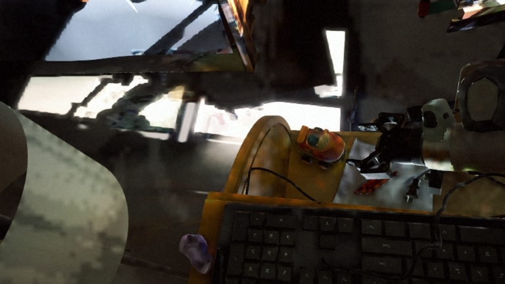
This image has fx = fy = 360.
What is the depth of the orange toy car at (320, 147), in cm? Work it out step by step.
Real size ≈ 12.7 cm
Opposite edges: (296, 139), (345, 155)
Size in pixels = √((345 − 296)² + (155 − 139)²) = 52 px
Depth = focal length × real size / size in pixels = 360 × 12.7 / 52 = 87.9 cm
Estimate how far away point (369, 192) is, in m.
0.831
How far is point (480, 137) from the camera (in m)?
0.579
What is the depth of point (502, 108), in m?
0.551
